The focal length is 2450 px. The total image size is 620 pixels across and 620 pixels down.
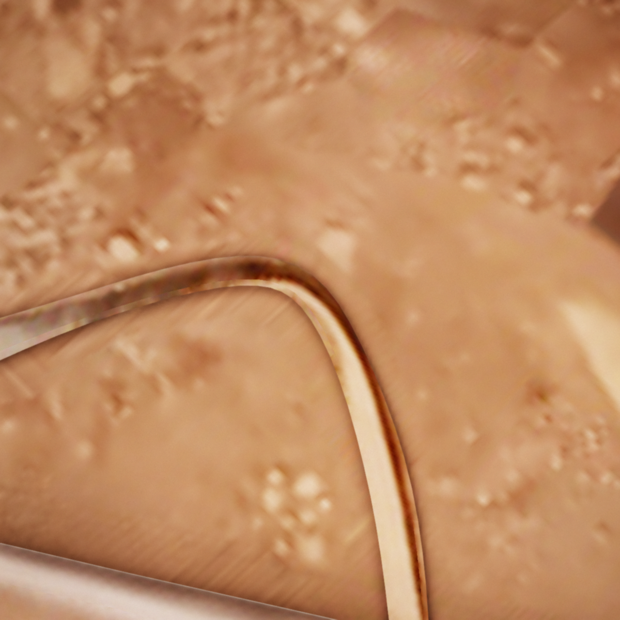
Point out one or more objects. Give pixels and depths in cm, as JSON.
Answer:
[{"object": "bent strip", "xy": [405, 548], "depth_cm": 57.0}]

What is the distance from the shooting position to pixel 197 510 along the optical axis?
0.58 metres

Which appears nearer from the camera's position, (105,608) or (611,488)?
(105,608)

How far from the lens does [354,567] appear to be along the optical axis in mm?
573

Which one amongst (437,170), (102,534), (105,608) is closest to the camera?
(105,608)

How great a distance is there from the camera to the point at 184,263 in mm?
603

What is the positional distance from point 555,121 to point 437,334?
6.6cm

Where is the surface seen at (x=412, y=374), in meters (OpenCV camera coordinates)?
(0.025, 0.016, 0.592)

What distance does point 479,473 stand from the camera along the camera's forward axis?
1.909ft

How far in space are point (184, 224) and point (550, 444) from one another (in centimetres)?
10.6

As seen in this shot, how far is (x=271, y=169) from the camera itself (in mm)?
613

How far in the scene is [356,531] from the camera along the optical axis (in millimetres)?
576

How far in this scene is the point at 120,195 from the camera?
0.61 m

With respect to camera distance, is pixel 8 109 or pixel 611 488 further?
pixel 8 109

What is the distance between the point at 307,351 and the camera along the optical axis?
0.59 m

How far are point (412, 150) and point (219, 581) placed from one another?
0.12m

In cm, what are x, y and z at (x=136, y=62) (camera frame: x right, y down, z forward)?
(-4.4, -6.3, 62.5)

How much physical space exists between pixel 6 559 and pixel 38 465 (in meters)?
0.04
